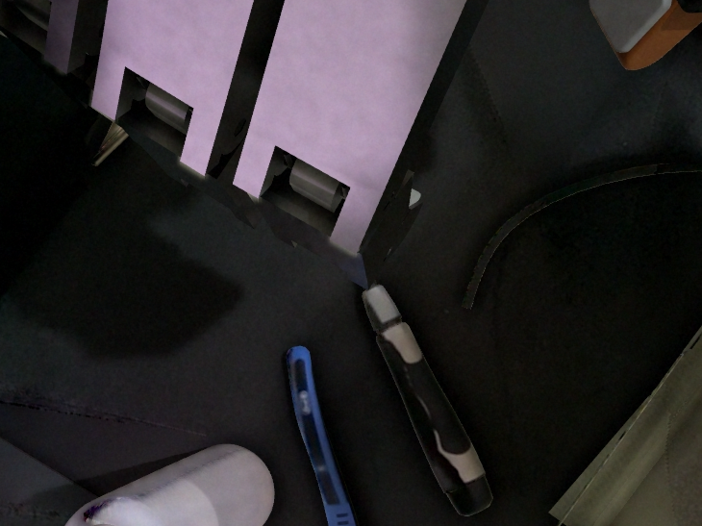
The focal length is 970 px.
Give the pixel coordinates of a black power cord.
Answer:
(506, 226)

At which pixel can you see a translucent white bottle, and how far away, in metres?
(231, 492), 0.425 metres

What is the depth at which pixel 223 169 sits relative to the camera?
224 millimetres

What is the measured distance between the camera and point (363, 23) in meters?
0.174

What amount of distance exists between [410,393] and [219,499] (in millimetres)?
102

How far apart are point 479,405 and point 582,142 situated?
0.441 ft

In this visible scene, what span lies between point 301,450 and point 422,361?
7.8 centimetres

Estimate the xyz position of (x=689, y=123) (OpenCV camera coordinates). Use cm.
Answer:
(15.7, -6.5, 45.6)

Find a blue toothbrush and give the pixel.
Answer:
(301, 388)

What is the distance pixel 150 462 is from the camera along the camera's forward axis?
497 mm

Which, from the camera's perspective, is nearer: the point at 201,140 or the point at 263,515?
the point at 201,140

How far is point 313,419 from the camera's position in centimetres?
47.2

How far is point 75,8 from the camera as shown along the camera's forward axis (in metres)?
0.203

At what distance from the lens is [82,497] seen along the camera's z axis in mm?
500

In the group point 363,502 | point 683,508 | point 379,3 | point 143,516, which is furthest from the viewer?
point 363,502

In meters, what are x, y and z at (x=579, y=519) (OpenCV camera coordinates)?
(0.104, 0.117, 0.447)

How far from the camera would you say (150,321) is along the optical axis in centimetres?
50.0

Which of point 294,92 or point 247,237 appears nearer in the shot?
point 294,92

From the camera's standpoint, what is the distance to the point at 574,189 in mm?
459

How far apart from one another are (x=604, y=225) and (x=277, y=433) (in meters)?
0.188
